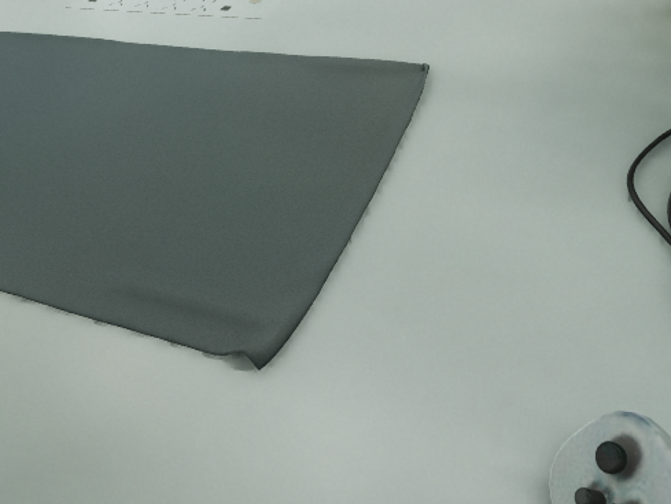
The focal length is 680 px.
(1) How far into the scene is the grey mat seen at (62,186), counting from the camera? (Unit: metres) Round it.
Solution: 0.52
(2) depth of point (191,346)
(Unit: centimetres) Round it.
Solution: 39
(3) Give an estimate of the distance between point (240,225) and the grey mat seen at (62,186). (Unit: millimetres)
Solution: 168
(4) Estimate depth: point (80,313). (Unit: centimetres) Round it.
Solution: 42
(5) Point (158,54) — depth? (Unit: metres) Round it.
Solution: 0.68
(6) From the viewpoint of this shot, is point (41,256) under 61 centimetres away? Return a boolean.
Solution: true
